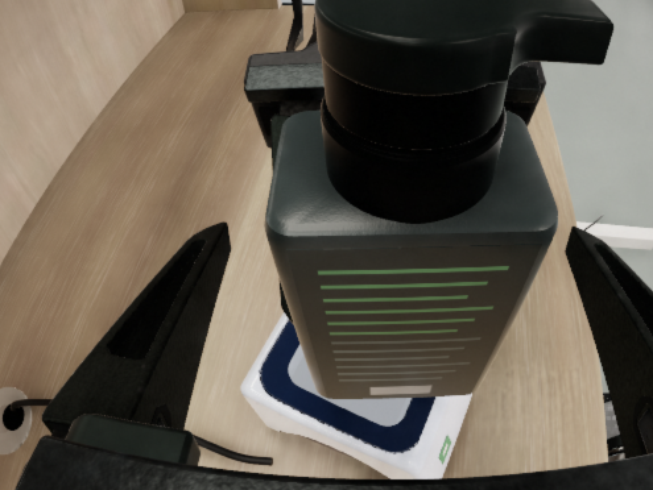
Seen from the camera, the spot at (474, 289) lies at a depth of 9.9 cm.
The spot at (513, 268) and the dark grey bottle at (475, 281) are 0.9 cm apart.
Checking the spot at (602, 250) against the spot at (513, 268), the one with less depth is the spot at (513, 268).
